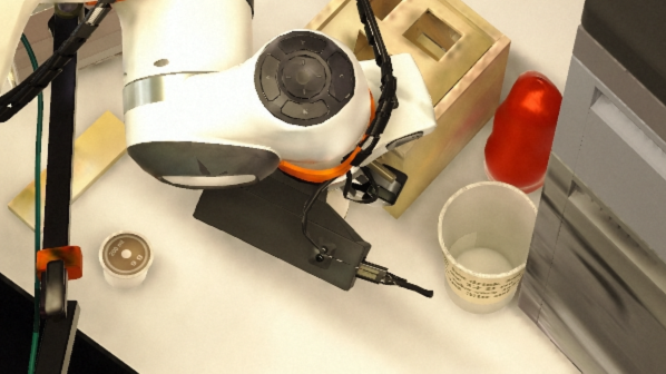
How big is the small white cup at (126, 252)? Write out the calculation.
True size: about 5.3 cm
Endpoints: (126, 230), (126, 289)
Size in pixels = 289 - 230 = 59 px
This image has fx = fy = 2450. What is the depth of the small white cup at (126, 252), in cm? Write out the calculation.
Depth = focal length * true size / size in pixels = 2450 * 5.3 / 59 = 220.1 cm
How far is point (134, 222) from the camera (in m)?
2.154
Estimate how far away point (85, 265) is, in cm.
213.5
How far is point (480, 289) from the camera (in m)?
2.054
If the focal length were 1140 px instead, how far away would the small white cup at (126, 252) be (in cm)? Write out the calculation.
Depth = focal length * true size / size in pixels = 1140 * 5.3 / 59 = 102.4 cm
